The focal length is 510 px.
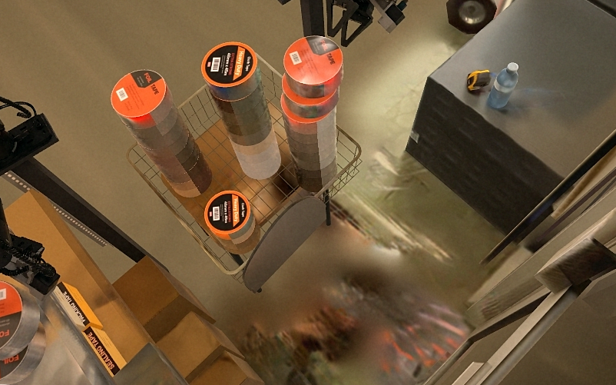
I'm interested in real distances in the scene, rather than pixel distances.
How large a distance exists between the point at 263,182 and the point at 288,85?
0.468 m

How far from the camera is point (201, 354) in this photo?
1496mm

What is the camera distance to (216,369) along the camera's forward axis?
1.519m

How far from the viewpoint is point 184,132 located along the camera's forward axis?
128.3 centimetres

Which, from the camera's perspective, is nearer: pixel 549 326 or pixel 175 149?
pixel 549 326

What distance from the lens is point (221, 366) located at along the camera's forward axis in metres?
1.521

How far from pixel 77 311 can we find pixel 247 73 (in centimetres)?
79.1

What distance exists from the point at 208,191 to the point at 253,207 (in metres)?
0.152

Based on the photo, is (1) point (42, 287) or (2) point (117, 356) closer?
(1) point (42, 287)

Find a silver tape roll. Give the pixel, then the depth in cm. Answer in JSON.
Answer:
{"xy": [320, 60], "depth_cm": 108.5}

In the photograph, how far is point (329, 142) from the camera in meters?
1.273

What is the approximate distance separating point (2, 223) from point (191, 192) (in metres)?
0.771

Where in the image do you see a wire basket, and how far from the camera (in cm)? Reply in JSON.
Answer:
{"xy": [180, 219], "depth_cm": 135.6}

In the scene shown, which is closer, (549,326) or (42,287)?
(42,287)

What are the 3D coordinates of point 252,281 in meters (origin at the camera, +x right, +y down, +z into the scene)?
(-0.154, 0.245, 1.379)

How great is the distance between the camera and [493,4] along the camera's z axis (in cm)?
219.2

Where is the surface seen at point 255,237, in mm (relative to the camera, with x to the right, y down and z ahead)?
(-148, 124, 1403)

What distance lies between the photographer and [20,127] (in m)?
1.082

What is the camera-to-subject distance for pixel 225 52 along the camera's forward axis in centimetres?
114.4
